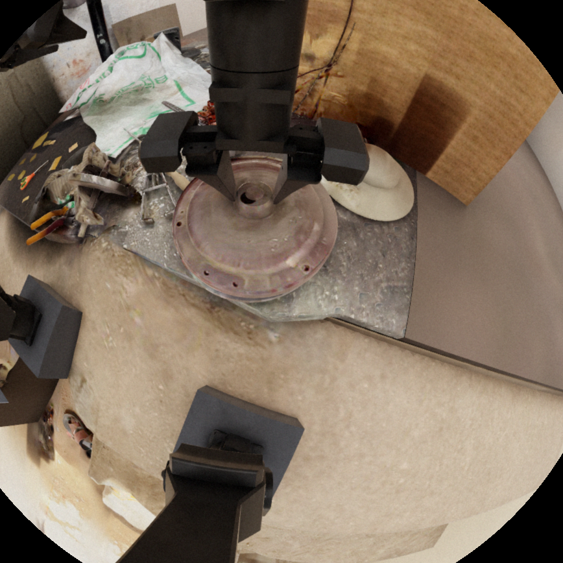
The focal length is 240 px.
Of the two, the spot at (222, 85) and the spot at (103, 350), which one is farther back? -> The spot at (103, 350) lies farther out.
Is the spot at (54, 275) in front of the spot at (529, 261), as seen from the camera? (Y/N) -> Y
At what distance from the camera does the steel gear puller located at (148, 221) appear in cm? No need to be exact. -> Looks like 31 centimeters.
